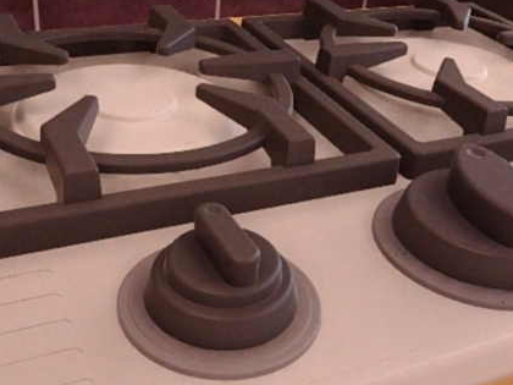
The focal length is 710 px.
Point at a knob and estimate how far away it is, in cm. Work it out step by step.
Location: (222, 264)
Endpoints: (167, 245), (276, 337)
Size in the image = √((276 - 167)² + (337 - 245)²) = 143 px
Real size ≈ 3.3 cm
Distance from the camera = focal length · real size / size in the image = 710 · 3.3 / 143 = 16.4 cm
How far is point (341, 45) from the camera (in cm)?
27.6
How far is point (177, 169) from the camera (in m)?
0.201
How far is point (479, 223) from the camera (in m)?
0.186
